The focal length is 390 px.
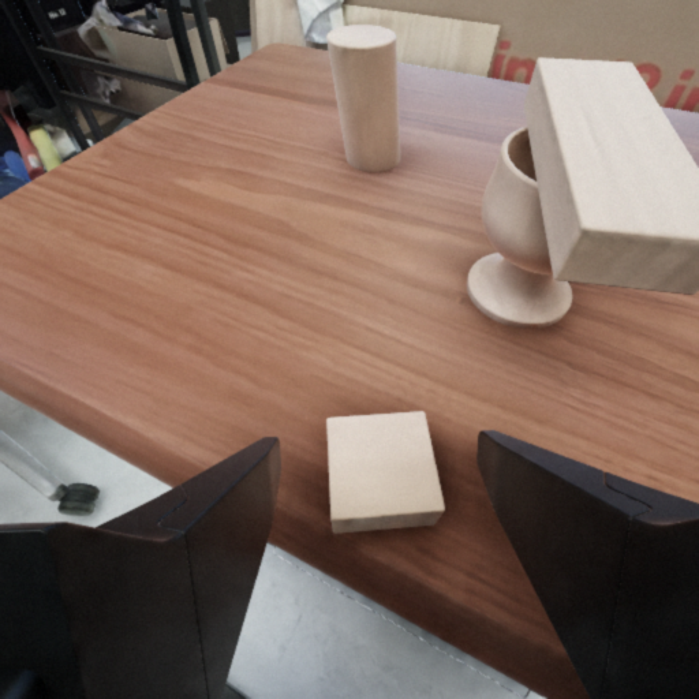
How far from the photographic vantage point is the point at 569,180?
0.282 ft

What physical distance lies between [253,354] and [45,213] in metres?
0.148

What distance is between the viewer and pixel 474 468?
4.78 inches

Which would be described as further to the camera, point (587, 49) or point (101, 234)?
point (587, 49)

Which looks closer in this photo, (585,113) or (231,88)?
(585,113)

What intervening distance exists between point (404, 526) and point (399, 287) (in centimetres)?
9.6

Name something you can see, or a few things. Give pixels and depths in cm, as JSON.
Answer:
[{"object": "wooden cylinder", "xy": [362, 71], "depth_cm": 17.6}, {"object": "wooden rectangular block", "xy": [643, 240], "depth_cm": 7.6}]

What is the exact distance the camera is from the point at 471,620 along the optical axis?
100mm

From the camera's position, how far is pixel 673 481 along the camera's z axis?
0.119 meters

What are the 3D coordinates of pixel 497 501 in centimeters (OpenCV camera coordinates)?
(3.6, 3.7, 9.5)

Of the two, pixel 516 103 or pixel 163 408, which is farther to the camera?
pixel 516 103

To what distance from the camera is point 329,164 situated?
0.227 m

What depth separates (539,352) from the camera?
14.7 cm

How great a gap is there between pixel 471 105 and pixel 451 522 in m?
0.274

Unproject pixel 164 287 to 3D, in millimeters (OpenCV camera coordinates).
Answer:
(-79, -27, 169)

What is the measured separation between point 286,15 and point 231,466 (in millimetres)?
417

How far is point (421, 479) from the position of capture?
4.07 inches

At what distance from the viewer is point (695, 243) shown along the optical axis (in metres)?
0.075
